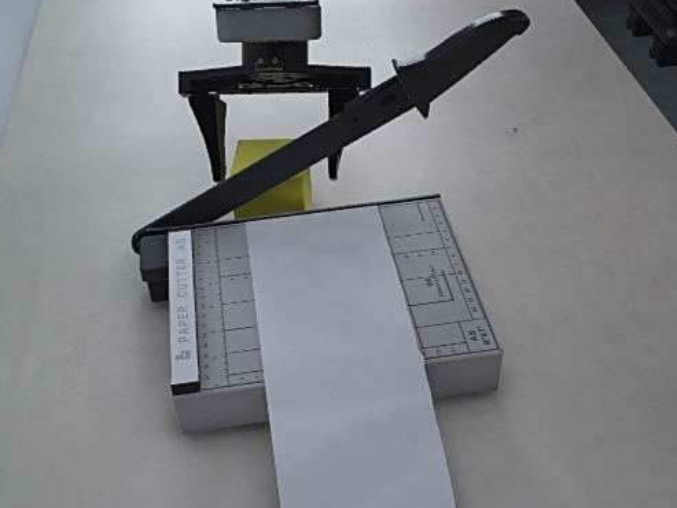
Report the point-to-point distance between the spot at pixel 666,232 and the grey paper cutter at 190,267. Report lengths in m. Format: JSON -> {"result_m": 0.391}
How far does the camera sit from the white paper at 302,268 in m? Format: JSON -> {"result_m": 0.689}
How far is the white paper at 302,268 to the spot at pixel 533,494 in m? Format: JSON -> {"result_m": 0.233}
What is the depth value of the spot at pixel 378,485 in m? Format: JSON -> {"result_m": 0.561}
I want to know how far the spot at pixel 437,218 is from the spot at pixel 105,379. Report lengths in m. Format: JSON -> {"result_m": 0.281}
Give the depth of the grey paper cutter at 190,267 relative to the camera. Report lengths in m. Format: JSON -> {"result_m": 0.683}
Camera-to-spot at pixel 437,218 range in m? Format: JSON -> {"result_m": 0.731}
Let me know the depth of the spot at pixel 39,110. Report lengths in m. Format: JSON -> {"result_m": 0.974}
